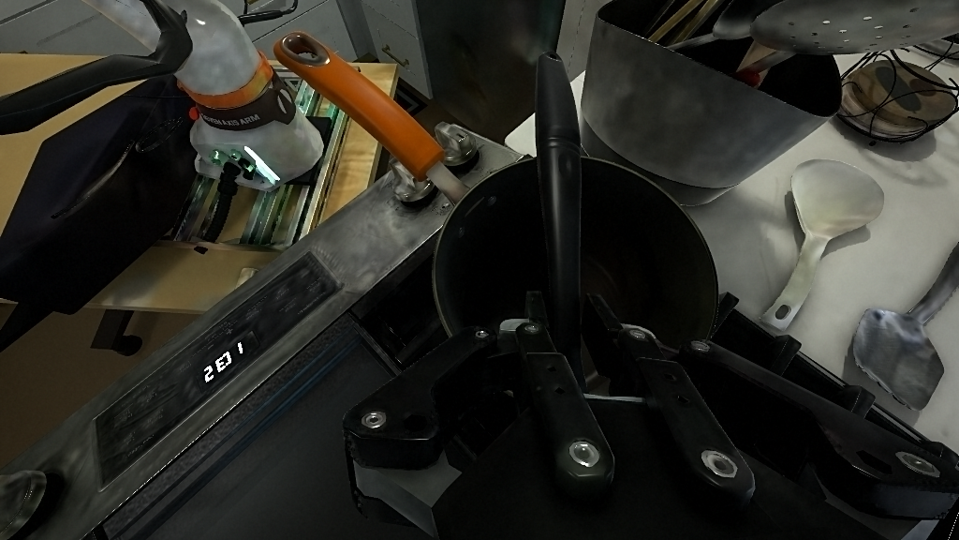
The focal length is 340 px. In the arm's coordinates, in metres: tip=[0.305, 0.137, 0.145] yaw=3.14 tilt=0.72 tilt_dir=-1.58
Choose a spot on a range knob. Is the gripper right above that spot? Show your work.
Range knob: at (462, 147)
Spot straight below the gripper: (529, 353)
Error right in the image: about -0.078 m
Error up in the image: about 0.228 m
Image right, in the arm's axes = (cos(yaw), sin(yaw)) = (cos(3.14), sin(3.14)) = (-1.000, 0.002)
Image up, in the arm's axes = (-sin(yaw), cos(yaw)) = (-0.002, -1.000)
Move = error right * image right + error up * image up = -0.078 * (-1.000, 0.002) + 0.228 * (-0.002, -1.000) = (0.078, -0.228) m
New position = tip + move = (0.305, 0.137) + (0.078, -0.228) = (0.383, -0.091) m
Length of the move = sqrt(0.078^2 + (-0.228)^2) = 0.241 m
Lined up (within 0.02 m)? 0.241 >= 0.02, so no
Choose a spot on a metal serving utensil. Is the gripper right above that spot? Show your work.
Metal serving utensil: at (907, 348)
Spot straight below the gripper: (529, 353)
Error right in the image: about 0.358 m
Error up in the image: about 0.033 m
Image right, in the arm's axes = (cos(yaw), sin(yaw)) = (cos(3.14), sin(3.14)) = (-1.000, 0.002)
Image up, in the arm's axes = (-sin(yaw), cos(yaw)) = (-0.002, -1.000)
Move = error right * image right + error up * image up = 0.358 * (-1.000, 0.002) + 0.033 * (-0.002, -1.000) = (-0.358, -0.032) m
New position = tip + move = (0.305, 0.137) + (-0.358, -0.032) = (-0.053, 0.105) m
Length of the move = sqrt((-0.358)^2 + (-0.032)^2) = 0.359 m
Lined up (within 0.02 m)? 0.359 >= 0.02, so no
